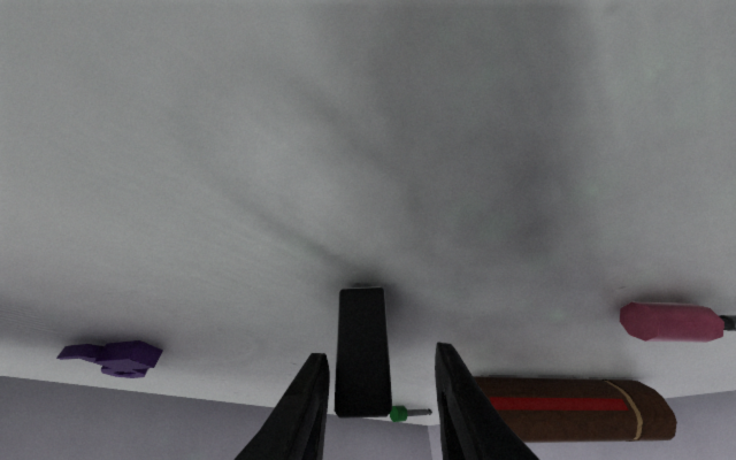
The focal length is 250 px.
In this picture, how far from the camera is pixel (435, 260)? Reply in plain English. Pixel (435, 260) is at a depth of 3.7 inches.
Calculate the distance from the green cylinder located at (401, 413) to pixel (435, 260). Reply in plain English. The direct distance between the green cylinder located at (401, 413) and pixel (435, 260) works out to 11.8 inches.
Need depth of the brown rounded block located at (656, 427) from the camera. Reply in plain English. The camera is separated from the brown rounded block located at (656, 427) by 8.0 inches.
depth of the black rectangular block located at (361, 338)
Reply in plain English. The distance from the camera to the black rectangular block located at (361, 338) comes out to 3.5 inches.
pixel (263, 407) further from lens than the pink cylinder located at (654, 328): yes
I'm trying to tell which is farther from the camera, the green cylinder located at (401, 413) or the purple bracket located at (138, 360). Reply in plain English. In terms of distance to the camera, between the green cylinder located at (401, 413) and the purple bracket located at (138, 360) the larger belongs to the green cylinder.
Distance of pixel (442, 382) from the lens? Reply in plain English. Looking through the camera, pixel (442, 382) is about 3.2 inches away.
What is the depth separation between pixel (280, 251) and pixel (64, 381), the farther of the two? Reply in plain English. Behind pixel (280, 251), at a greater camera distance, sits pixel (64, 381), by 4.7 inches.
